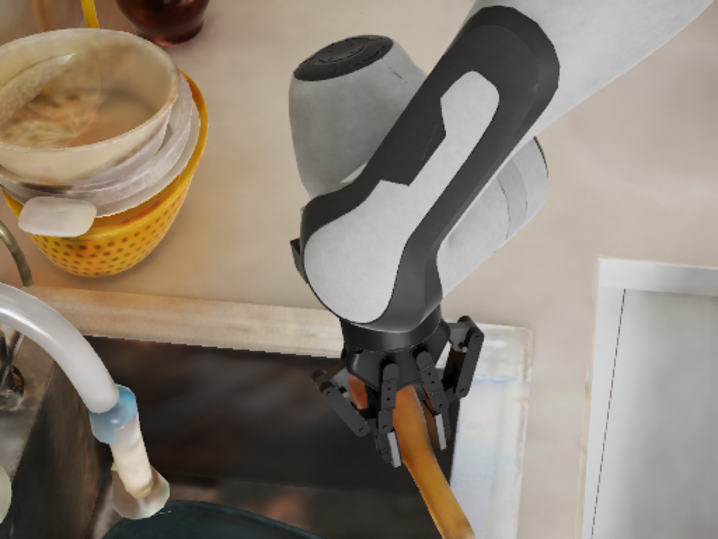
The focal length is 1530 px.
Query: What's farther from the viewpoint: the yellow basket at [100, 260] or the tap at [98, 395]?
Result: Between the tap at [98, 395] and the yellow basket at [100, 260], the one that lies farther from the camera is the yellow basket.
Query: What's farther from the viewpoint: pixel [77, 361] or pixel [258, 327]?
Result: Between pixel [258, 327] and pixel [77, 361], the one that lies farther from the camera is pixel [258, 327].
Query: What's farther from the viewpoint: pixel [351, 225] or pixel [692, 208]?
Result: Between pixel [692, 208] and pixel [351, 225], the one that lies farther from the camera is pixel [692, 208].
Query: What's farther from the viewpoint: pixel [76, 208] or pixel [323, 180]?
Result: Between pixel [323, 180] and pixel [76, 208], the one that lies farther from the camera is pixel [76, 208].
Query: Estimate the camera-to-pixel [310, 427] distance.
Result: From the lens, pixel [310, 427] is about 1.41 m away.
